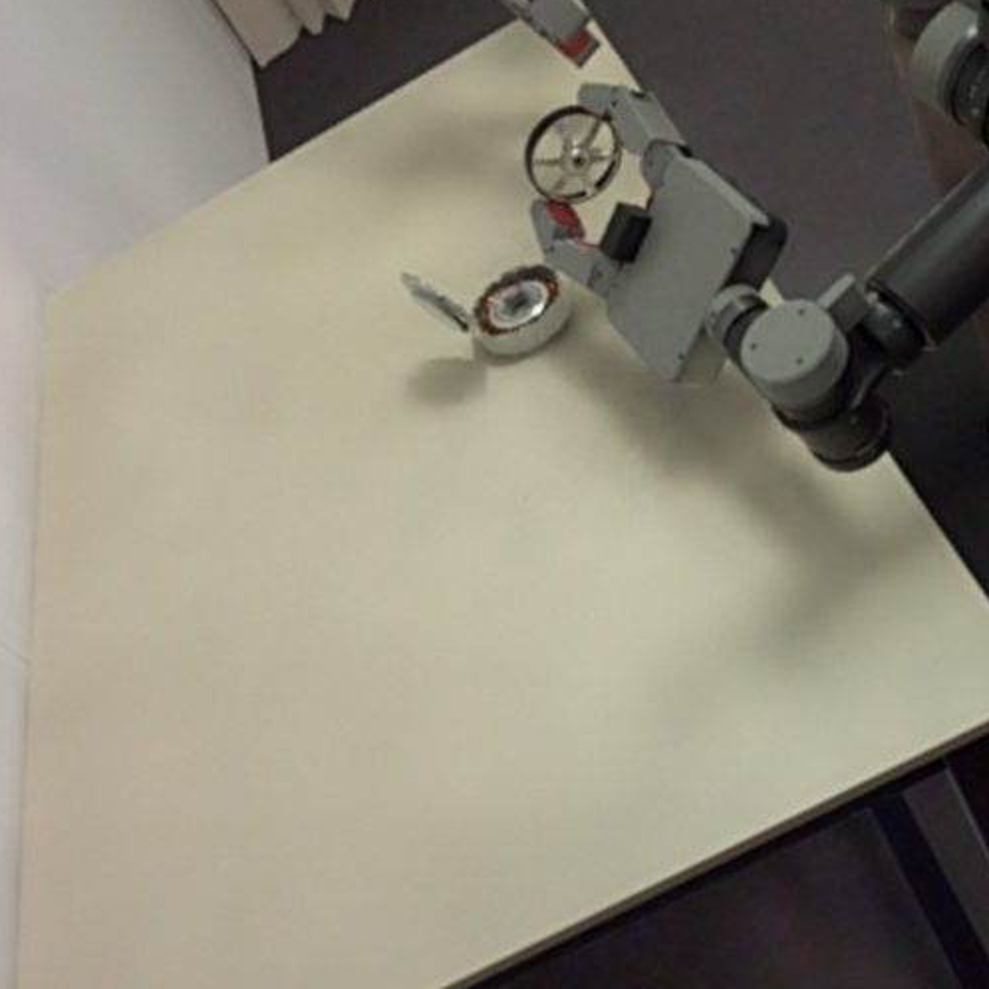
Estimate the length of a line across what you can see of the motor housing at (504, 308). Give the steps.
Actual size ≈ 12.9 cm
Endpoints: (431, 314), (569, 304)
Size in pixels = √((569 - 431)² + (314 - 304)²) = 138 px
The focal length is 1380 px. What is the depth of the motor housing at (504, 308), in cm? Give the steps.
Depth = focal length · actual size / size in pixels = 1380 · 12.9 / 138 = 129.0 cm
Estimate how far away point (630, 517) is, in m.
1.10
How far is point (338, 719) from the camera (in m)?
1.10
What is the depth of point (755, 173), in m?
2.65
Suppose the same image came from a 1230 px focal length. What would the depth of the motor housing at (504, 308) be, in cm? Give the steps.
Depth = focal length · actual size / size in pixels = 1230 · 12.9 / 138 = 115.0 cm
